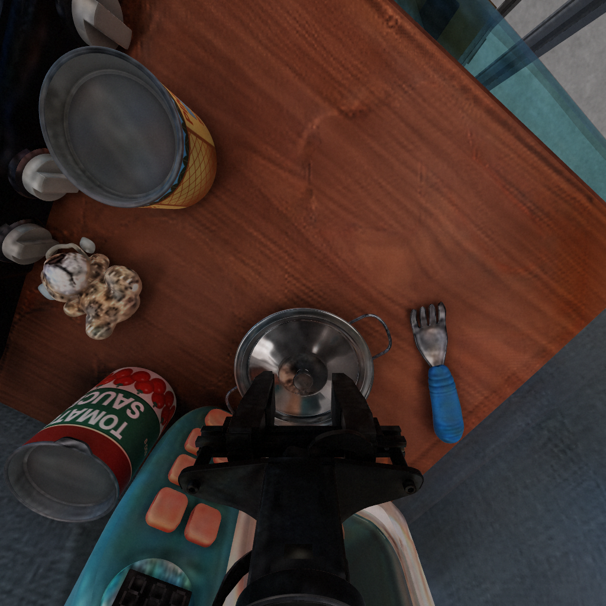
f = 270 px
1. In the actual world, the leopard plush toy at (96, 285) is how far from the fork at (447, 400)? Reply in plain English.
Measured in 3D, the distance from the leopard plush toy at (96, 285) to the fork at (447, 400) is 10.8 inches.
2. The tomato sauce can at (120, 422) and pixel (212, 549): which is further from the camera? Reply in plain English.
Of the tomato sauce can at (120, 422) and pixel (212, 549), the one sitting further away is the tomato sauce can at (120, 422).
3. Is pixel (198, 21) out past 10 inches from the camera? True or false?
False
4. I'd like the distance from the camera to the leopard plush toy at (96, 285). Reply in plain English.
From the lens, the leopard plush toy at (96, 285) is about 7.3 inches away.
